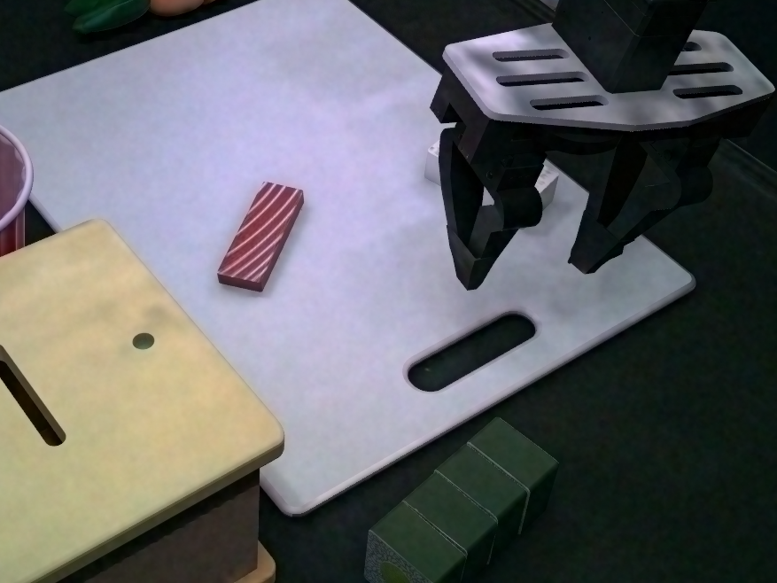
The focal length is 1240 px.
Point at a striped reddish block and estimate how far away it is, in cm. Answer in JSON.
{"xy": [252, 250], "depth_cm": 67.4}
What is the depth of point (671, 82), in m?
0.511
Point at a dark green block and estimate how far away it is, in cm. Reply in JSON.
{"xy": [510, 501], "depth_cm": 54.2}
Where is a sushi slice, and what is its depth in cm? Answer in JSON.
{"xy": [445, 504], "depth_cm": 53.9}
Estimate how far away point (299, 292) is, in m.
0.667
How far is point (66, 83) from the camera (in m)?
0.788
